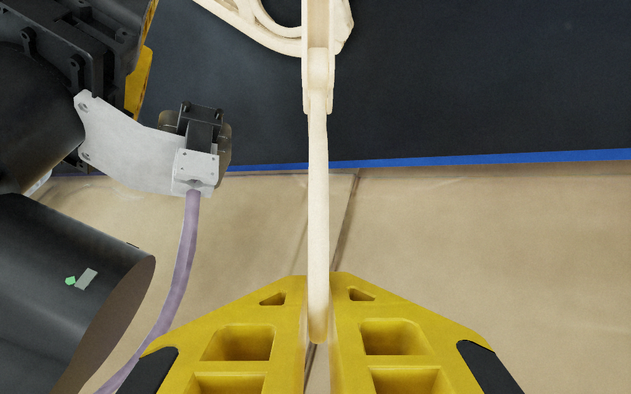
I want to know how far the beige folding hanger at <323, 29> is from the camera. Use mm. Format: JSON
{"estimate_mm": 115}
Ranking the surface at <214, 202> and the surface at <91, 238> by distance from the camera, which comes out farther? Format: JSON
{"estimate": "surface at <214, 202>"}
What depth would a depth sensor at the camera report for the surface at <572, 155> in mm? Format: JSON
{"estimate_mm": 316}
